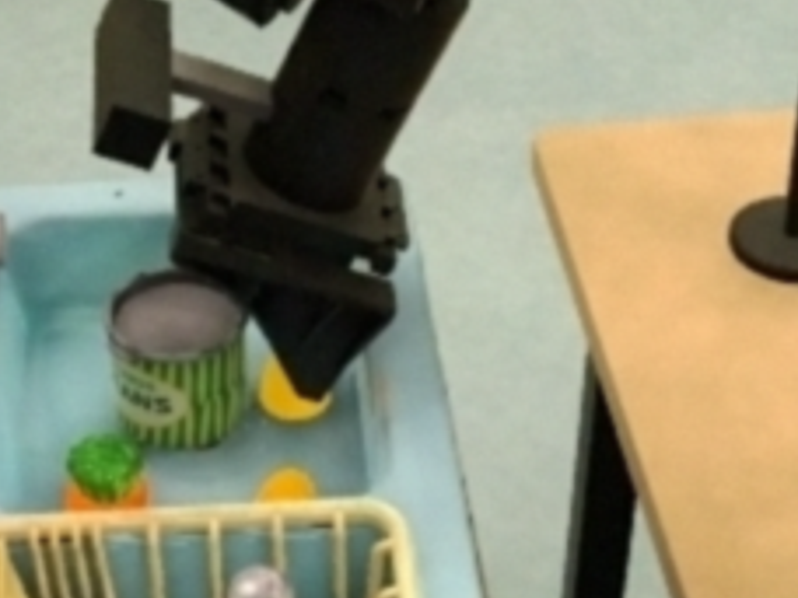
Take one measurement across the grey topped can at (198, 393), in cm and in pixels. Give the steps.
Physical size ≈ 6.1 cm
Edge pixels: (116, 404), (247, 387)
Apparent size = √((247 − 116)² + (404 − 387)²) = 132 px
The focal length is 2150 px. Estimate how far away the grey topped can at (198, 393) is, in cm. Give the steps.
Depth = focal length × physical size / apparent size = 2150 × 6.1 / 132 = 99.4 cm
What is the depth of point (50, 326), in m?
1.059
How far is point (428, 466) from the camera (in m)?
0.895
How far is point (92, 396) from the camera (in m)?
1.019
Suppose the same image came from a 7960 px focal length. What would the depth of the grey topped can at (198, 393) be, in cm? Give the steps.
Depth = focal length × physical size / apparent size = 7960 × 6.1 / 132 = 367.8 cm
